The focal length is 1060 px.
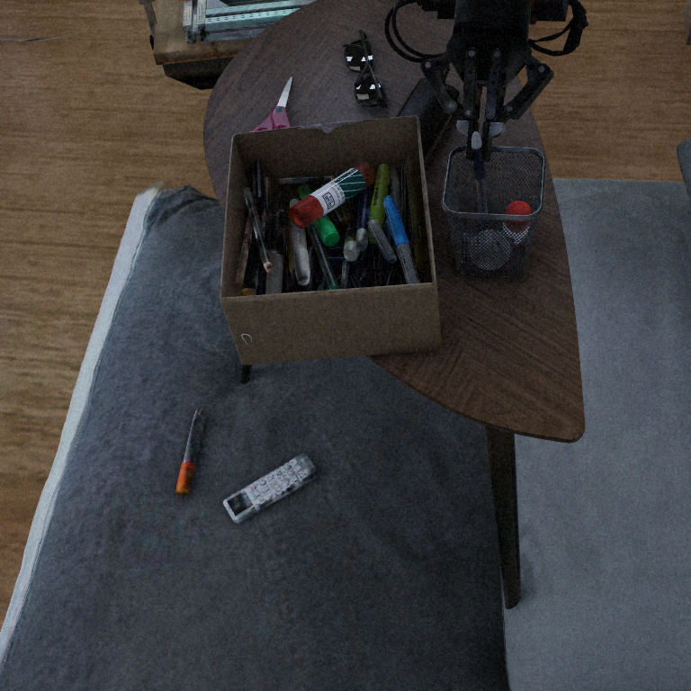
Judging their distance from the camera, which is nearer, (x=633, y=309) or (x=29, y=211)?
(x=633, y=309)

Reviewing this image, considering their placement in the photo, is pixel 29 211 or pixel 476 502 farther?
pixel 29 211

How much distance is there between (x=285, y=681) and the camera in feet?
4.461

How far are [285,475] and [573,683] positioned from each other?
510 millimetres

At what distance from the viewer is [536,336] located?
1062 millimetres

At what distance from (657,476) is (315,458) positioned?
49.6cm

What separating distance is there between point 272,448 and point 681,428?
1.933 feet

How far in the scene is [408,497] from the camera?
4.913 ft

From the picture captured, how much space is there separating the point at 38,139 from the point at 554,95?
4.367ft

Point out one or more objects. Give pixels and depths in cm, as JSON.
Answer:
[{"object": "white remote", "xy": [264, 486], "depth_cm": 153.0}, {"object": "wire basket", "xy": [467, 264], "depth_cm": 109.5}, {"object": "dark blue pen", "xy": [477, 142], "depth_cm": 104.2}]

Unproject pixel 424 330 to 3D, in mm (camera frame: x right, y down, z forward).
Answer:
(77, -14, 1032)

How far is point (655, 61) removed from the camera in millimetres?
2718

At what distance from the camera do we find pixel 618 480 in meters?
1.322

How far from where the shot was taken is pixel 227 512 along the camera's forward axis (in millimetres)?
1526

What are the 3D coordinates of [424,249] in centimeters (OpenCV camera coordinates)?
(8.5, -10.3, 114.1)

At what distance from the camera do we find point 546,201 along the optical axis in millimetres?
1173

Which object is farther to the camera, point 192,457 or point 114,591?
point 192,457

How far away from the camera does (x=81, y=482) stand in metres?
1.602
